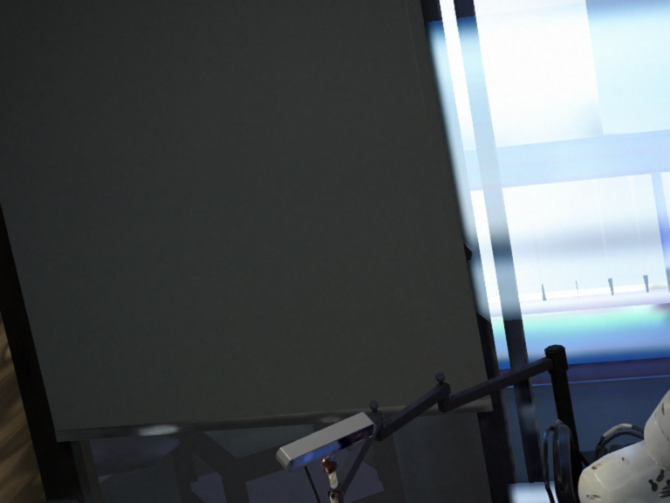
Input: For this photo, is point (608, 485) or point (564, 410) closer to the camera?
Output: Point (608, 485)
Input: If I drew a straight line from point (290, 447) to point (424, 398), how long would it be in centimetres? A rough figure will do. Say it as you would aloud.
Output: Fifty-two centimetres
Input: how far away is point (608, 485) from point (316, 493)
In centimetres, please. A rough figure will do. Say it as you would aloud.
Output: Fifty-five centimetres
Input: What's the depth of point (569, 400) in this frame in centimetres? A rough figure will do. Say it as you would aloud.
Output: Four hundred twenty-one centimetres
Input: Give me the depth of point (316, 493). In centimetres, please. A rough figure will do. Say it as you would aloud.
Output: Three hundred seventy-three centimetres
Input: What depth does the camera see point (424, 398) at in centimetres? A rough figure will do. Say it as you would aloud.
Output: Four hundred two centimetres
